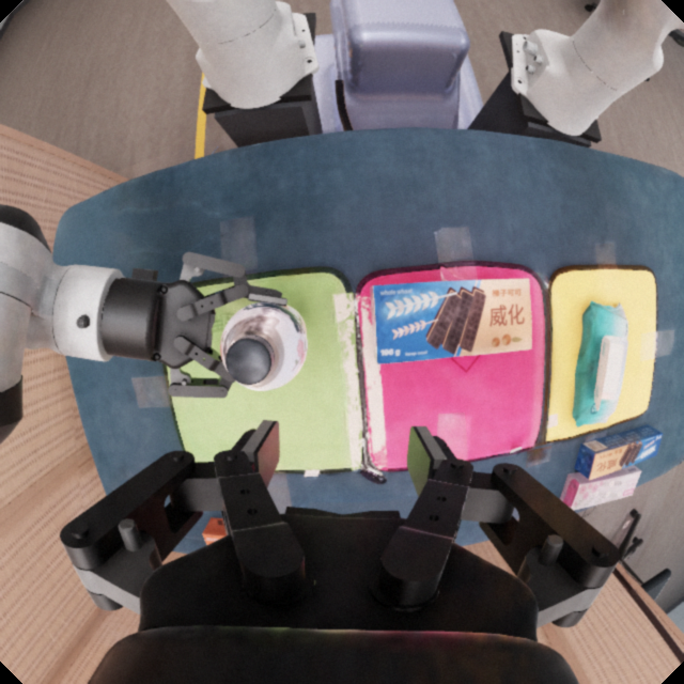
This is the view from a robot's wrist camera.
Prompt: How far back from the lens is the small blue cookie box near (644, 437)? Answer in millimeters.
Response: That's 395 mm.

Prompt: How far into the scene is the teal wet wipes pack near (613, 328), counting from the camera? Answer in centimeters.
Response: It's 38.0 cm away.

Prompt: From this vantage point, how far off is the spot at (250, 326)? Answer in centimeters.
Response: Close to 20.6 cm.

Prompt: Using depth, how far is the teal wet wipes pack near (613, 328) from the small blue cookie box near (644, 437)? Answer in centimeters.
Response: I'd say 24.6 cm.

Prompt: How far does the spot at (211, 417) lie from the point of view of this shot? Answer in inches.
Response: Depth: 17.8 in.

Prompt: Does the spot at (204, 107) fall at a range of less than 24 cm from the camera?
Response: Nope

